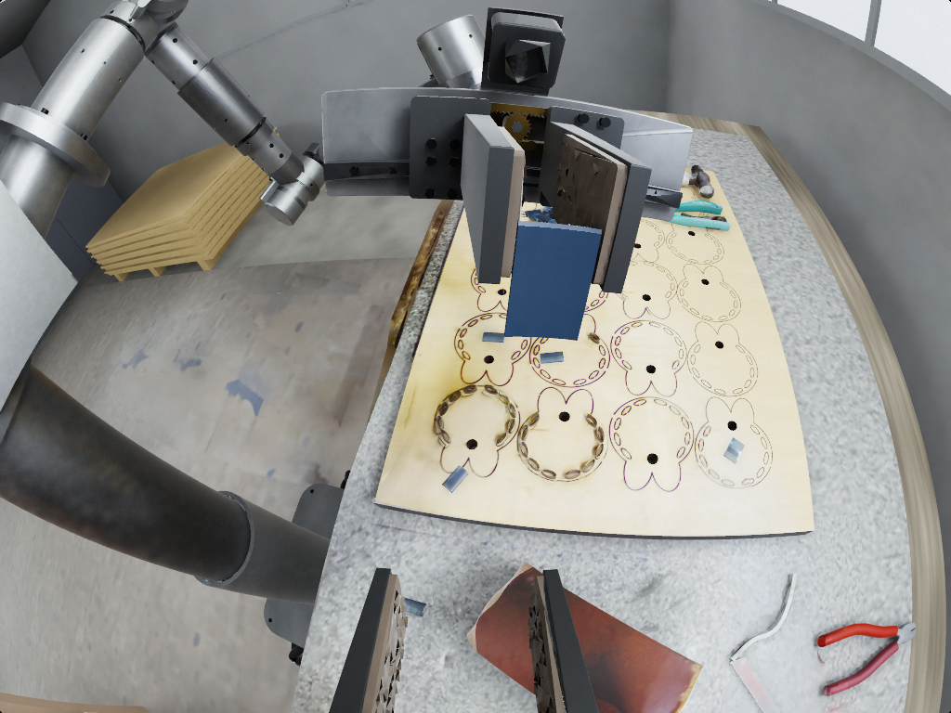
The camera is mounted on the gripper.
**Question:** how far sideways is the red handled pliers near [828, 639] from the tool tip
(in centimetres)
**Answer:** right: 31.0

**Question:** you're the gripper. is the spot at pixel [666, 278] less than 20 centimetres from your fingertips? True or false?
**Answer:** false

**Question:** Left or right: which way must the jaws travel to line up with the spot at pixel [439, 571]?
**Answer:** left

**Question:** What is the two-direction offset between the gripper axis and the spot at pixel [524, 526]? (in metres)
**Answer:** right: 0.043, down: 0.137

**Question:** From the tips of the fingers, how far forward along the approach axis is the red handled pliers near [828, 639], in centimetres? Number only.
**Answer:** 3.1

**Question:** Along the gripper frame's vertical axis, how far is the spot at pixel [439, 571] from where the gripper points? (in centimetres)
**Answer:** down: 18.0

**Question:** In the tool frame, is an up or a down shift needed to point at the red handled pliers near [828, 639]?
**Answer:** down

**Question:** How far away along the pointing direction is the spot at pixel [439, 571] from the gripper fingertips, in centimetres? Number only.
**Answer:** 16.9

